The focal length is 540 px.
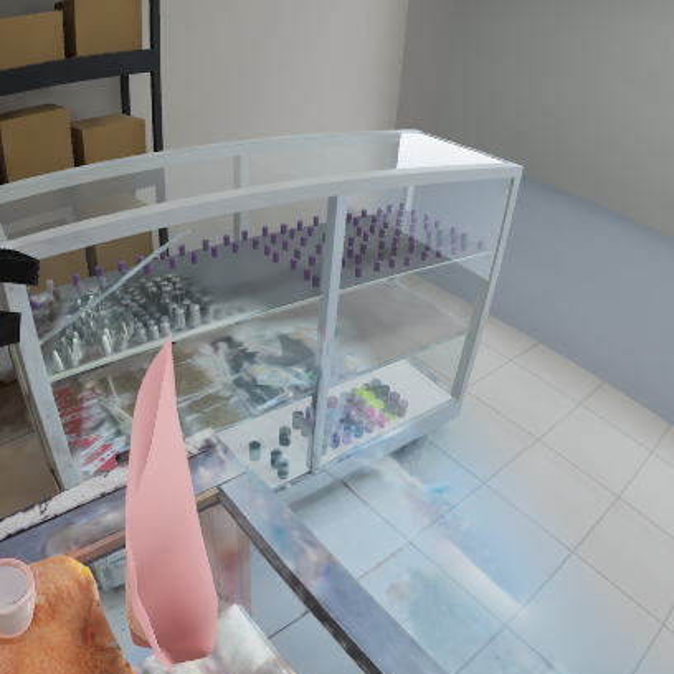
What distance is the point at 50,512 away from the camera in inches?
15.82

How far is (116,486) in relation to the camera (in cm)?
43.9

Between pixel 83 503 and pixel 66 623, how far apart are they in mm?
126

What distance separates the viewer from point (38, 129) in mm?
1506

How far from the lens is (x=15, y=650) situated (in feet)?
0.939

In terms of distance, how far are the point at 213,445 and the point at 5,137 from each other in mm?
1529

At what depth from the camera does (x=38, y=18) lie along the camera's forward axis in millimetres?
1324

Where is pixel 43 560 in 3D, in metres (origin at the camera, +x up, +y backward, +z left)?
(-0.172, -0.355, 0.231)

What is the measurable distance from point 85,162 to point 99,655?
69.34 inches

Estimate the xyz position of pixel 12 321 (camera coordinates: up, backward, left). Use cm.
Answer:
(1.9, -36.7, 25.0)

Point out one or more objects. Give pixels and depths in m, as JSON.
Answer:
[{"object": "pink pouch", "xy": [170, 575], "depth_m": 0.247}, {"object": "translucent plastic container", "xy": [7, 580], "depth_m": 0.294}]

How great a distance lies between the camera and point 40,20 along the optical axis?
4.367 ft

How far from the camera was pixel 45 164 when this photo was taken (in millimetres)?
1577

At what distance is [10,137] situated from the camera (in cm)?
145.0
